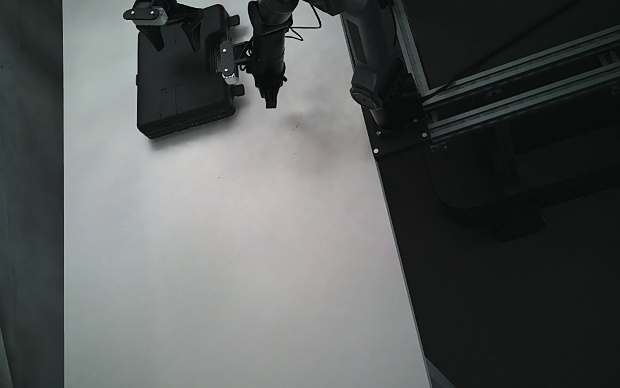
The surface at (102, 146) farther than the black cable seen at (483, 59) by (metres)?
0.21 m
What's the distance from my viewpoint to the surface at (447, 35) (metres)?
1.46 m
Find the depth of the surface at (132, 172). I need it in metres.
1.56 m
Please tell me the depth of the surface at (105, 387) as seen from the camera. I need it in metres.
1.37 m
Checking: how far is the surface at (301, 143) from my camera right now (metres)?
1.44 m
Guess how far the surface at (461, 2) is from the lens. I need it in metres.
1.48 m
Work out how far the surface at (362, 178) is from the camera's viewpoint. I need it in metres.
1.36 m
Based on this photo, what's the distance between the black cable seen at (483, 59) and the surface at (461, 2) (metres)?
0.15 m
